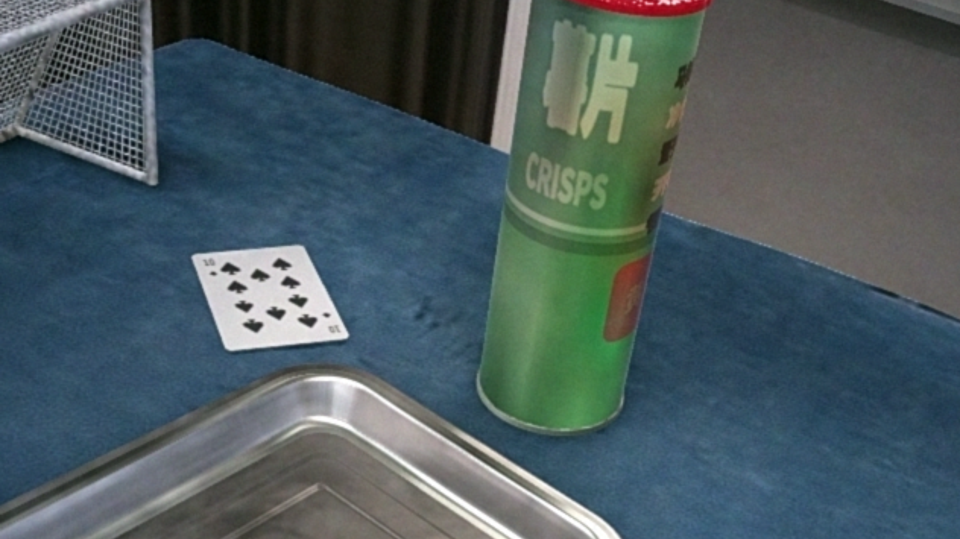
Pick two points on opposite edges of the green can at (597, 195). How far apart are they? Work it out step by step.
Physical span ~ 6.5 cm
Edge pixels: (506, 183), (663, 204)
Span in pixels = sqrt((663 - 506)**2 + (204 - 183)**2) = 158 px
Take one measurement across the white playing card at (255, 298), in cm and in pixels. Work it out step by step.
Physical span ~ 5.7 cm
Edge pixels: (208, 303), (326, 291)
Span in pixels = sqrt((326 - 208)**2 + (303 - 291)**2) = 119 px
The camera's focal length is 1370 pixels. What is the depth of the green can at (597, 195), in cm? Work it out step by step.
Distance from the camera = focal length * physical span / span in pixels = 1370 * 6.5 / 158 = 56.4 cm
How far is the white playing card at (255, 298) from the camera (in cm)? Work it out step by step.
Distance from the camera = focal length * physical span / span in pixels = 1370 * 5.7 / 119 = 65.6 cm
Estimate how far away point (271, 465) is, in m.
0.561
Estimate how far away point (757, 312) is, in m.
0.724
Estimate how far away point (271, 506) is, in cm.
54.0
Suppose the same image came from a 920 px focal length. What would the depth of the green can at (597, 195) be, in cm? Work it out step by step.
Distance from the camera = focal length * physical span / span in pixels = 920 * 6.5 / 158 = 37.8 cm
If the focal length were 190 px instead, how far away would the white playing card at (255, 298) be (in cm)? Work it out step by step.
Distance from the camera = focal length * physical span / span in pixels = 190 * 5.7 / 119 = 9.1 cm
